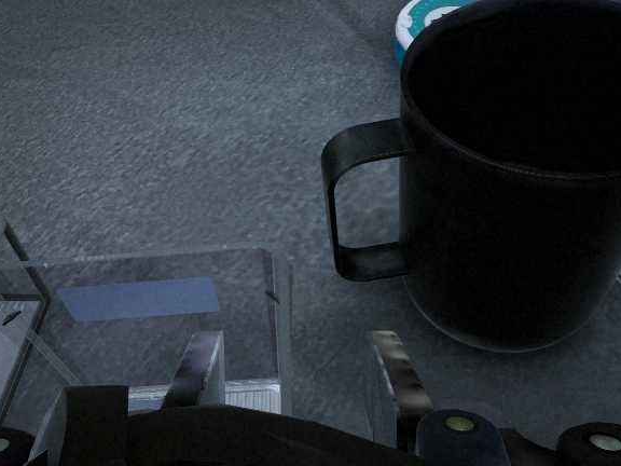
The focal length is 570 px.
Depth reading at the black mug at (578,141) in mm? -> 217 mm
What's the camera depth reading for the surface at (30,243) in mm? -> 281 mm
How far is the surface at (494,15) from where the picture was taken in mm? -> 192 mm
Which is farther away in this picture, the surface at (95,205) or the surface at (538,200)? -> The surface at (95,205)
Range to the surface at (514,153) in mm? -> 236 mm
